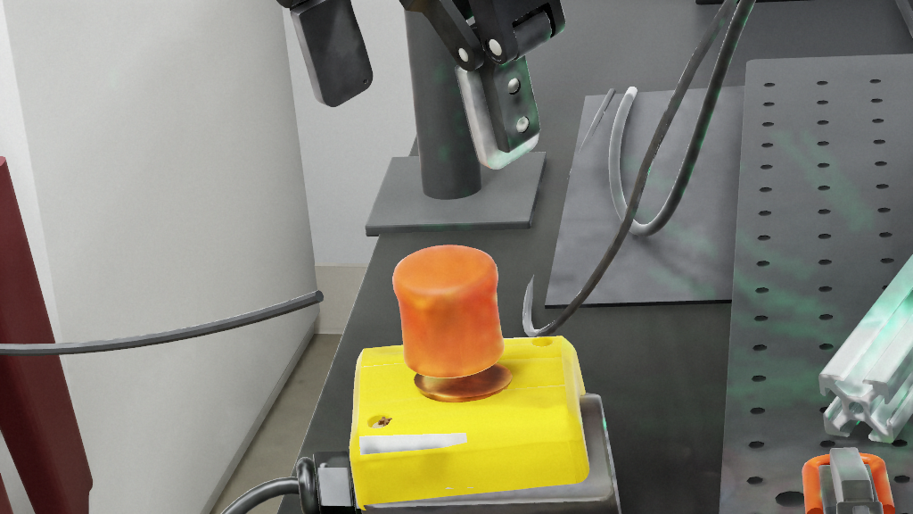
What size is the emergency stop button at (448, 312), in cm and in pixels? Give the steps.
Real size ≈ 4.7 cm
Opposite edges: (441, 245), (456, 377)
Size in pixels = √((456 - 441)² + (377 - 245)²) = 133 px
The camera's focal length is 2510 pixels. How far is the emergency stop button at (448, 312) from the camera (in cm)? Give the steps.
Depth = focal length × real size / size in pixels = 2510 × 4.7 / 133 = 88.7 cm
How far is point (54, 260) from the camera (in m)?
2.138
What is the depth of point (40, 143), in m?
2.107
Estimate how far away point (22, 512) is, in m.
2.241
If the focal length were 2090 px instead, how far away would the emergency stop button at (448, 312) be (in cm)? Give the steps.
Depth = focal length × real size / size in pixels = 2090 × 4.7 / 133 = 73.9 cm
